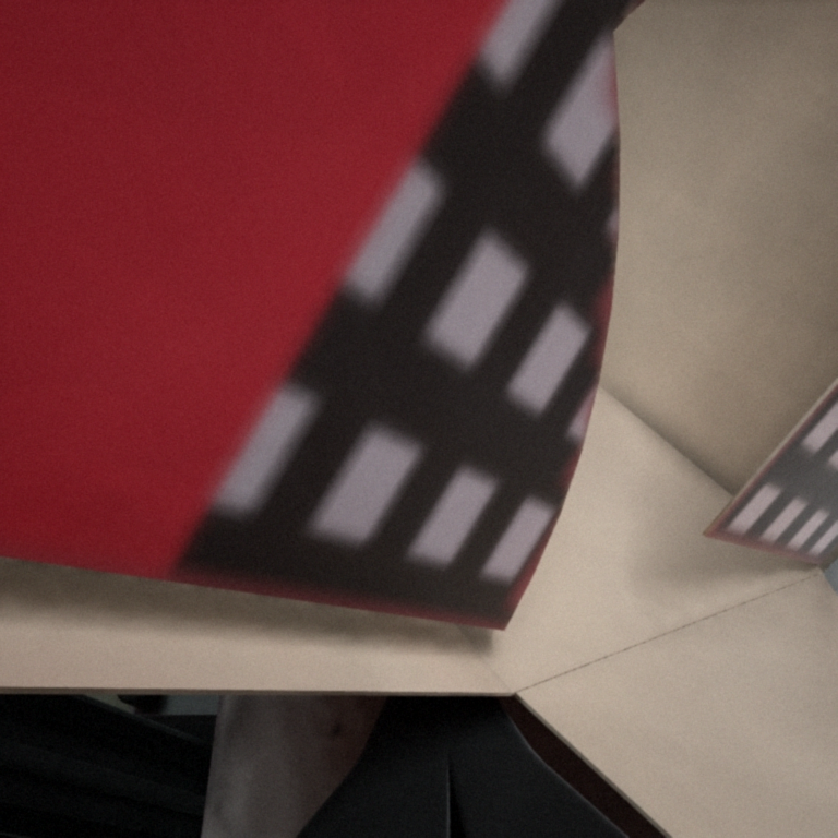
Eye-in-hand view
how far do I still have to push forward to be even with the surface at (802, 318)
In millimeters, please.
51 mm
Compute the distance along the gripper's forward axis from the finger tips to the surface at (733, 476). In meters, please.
0.042 m
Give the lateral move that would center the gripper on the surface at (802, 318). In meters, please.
0.062 m to the right
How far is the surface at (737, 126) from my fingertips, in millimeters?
110 mm
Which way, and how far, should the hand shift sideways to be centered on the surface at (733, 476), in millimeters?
51 mm to the right
